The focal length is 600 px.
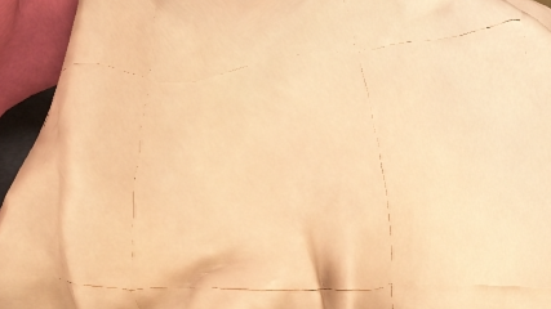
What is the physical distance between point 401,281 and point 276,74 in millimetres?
74

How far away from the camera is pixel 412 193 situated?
6.90 inches

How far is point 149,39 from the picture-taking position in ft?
0.706

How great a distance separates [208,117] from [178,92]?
0.061ft

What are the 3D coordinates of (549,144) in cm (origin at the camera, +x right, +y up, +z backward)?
(9.0, 0.3, -20.2)

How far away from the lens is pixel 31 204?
17.7 centimetres

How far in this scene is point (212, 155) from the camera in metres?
0.182

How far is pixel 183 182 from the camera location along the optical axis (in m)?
0.181

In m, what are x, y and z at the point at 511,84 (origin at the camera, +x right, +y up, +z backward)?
(0.081, 0.024, -0.209)

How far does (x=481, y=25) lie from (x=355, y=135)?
0.230 ft

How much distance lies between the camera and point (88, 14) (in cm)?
20.8

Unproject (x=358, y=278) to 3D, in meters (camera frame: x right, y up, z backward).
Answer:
(0.022, -0.033, -0.159)

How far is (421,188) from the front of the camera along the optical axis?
177 mm

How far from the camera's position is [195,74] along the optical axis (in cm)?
20.7

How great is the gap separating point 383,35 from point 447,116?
0.035m

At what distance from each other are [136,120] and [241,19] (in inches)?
2.51

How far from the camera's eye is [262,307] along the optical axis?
0.512 feet

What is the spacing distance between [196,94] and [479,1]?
0.104m
